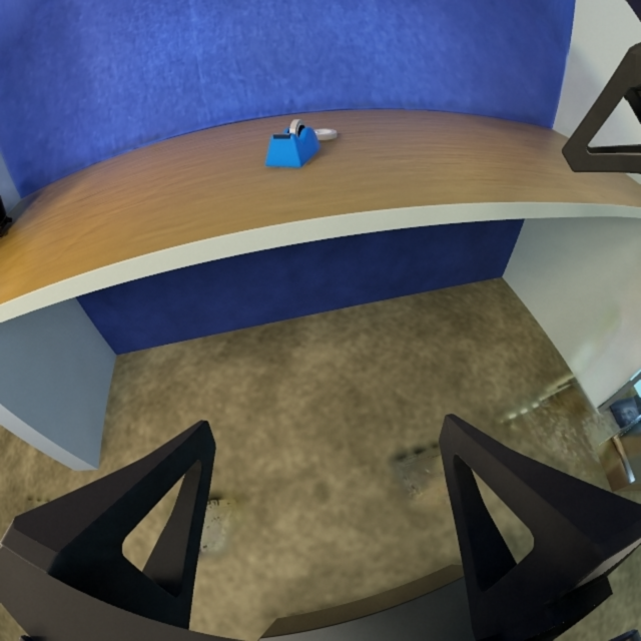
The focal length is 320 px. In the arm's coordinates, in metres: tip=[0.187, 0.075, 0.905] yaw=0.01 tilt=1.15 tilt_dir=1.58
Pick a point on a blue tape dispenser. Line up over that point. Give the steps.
Blue tape dispenser: pixel (286, 151)
Going straight down, the gripper lands at: (332, 531)
Error right in the picture ≈ -0.049 m
Error up in the picture ≈ 0.413 m
Picture right, in the arm's axes = (cos(yaw), sin(yaw)) = (cos(0.01), sin(0.01)) = (1.000, 0.010)
Picture up, in the arm's axes = (-sin(yaw), cos(yaw)) = (-0.010, 1.000)
Move = error right × picture right + error up × picture up = -0.049 × (1.000, 0.010) + 0.413 × (-0.010, 1.000) = (-0.053, 0.413) m
New position = tip + move = (0.187, 0.075) + (-0.053, 0.413) = (0.134, 0.488) m
Distance to move = √((-0.053)² + 0.413²) = 0.416 m
Already lined up (within 0.02 m)? 0.416 ≥ 0.02, so no
